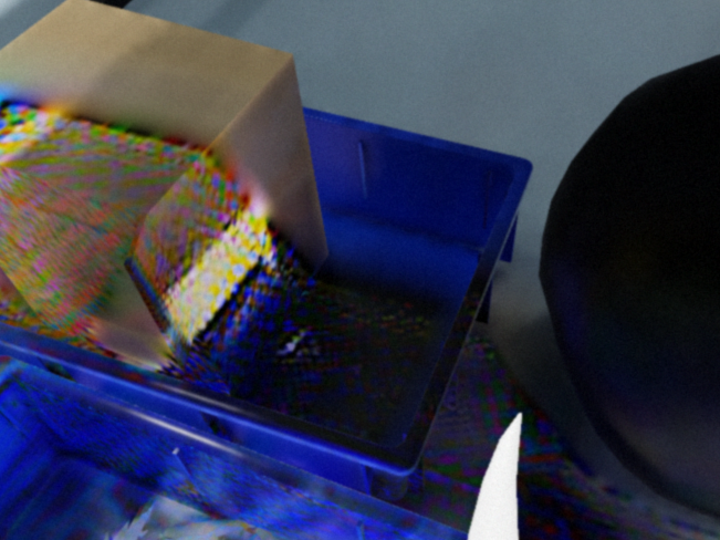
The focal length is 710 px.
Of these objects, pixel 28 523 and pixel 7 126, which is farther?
pixel 28 523

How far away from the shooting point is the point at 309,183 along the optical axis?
0.85m

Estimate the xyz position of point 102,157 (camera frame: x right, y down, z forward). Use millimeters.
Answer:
(-220, -94, 654)

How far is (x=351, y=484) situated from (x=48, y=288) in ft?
1.31

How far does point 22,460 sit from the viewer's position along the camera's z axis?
29.59 inches

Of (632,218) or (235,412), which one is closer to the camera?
(632,218)

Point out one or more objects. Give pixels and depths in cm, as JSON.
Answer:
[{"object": "cardboard box", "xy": [165, 255], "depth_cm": 63.8}]

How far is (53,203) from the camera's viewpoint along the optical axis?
26.14 inches

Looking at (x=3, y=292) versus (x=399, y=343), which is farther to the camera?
(x=3, y=292)

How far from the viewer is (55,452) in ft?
2.59

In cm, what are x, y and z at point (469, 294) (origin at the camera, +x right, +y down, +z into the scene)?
(11.3, 2.6, 71.5)

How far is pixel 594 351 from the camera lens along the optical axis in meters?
0.59

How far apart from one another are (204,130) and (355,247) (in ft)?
1.11

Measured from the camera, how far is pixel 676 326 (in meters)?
0.53

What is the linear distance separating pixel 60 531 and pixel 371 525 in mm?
356

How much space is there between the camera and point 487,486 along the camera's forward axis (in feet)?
0.42

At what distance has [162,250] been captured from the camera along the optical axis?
0.63 metres

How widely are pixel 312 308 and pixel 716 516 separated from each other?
521mm
